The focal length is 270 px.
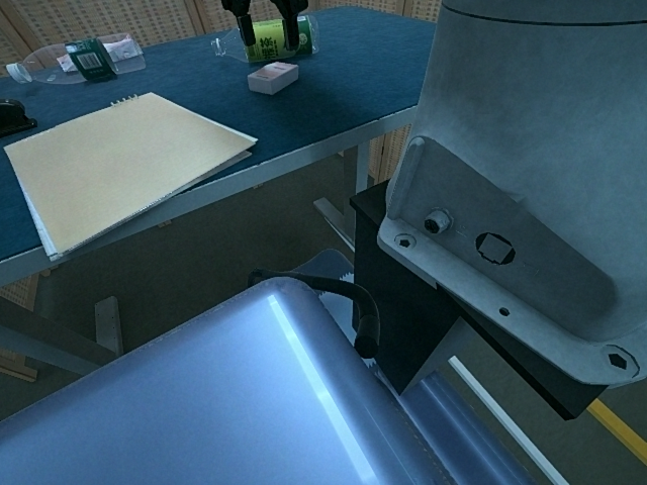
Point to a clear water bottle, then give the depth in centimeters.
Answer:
(77, 68), 51.1 centimeters

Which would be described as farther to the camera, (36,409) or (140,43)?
(140,43)

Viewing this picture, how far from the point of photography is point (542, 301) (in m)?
0.157

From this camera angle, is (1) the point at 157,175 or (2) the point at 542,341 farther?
(1) the point at 157,175

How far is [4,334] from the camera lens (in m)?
0.589

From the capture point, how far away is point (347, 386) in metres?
0.129

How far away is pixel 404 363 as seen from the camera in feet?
1.157

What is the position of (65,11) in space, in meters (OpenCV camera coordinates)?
(-0.744, -0.665, 0.766)

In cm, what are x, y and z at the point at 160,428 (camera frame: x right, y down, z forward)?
(-7.5, 8.5, 12.2)

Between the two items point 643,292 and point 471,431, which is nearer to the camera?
point 643,292

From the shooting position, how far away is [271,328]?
0.149 metres

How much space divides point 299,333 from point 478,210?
127 millimetres

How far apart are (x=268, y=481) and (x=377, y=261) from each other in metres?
0.215

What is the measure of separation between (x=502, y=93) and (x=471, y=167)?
36 millimetres

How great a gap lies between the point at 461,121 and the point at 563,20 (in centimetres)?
5.1

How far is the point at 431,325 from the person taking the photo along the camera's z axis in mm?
250

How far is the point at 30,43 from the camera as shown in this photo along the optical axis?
0.766m

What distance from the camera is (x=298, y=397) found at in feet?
0.413
